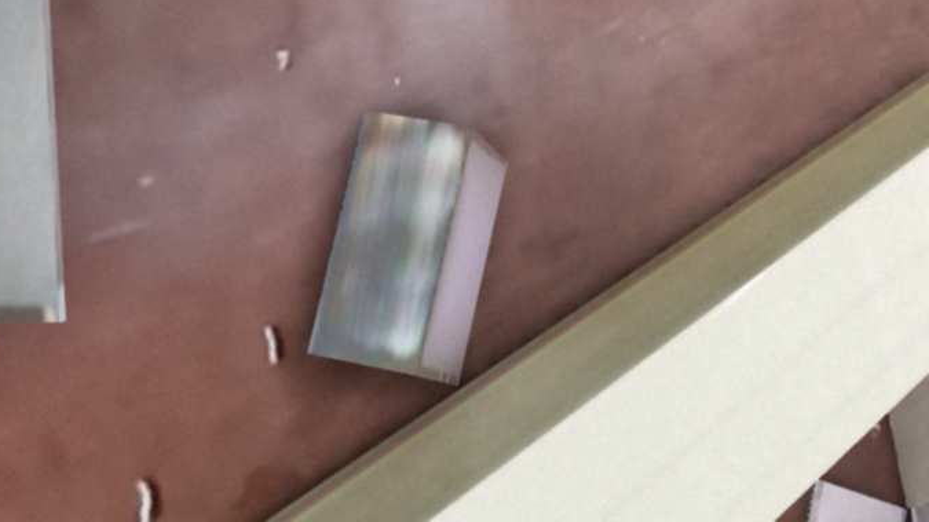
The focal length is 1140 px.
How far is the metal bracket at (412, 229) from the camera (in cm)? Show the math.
Actual size ~ 5.6 cm
Edges: (382, 368), (437, 121)
Size in pixels = sqrt((437 - 382)**2 + (368 - 121)**2) = 253 px
Depth = focal length * actual size / size in pixels = 1140 * 5.6 / 253 = 25.2 cm
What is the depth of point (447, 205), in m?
0.251
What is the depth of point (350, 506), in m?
0.243
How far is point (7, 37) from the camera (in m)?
0.165
